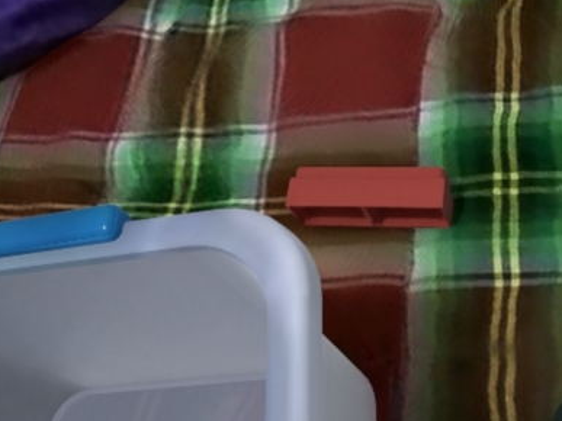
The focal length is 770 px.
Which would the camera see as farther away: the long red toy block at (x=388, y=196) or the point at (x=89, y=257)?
The long red toy block at (x=388, y=196).
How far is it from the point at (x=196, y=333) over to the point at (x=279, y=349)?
The distance is about 9.4 cm.
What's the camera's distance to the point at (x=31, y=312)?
About 25.4 cm.
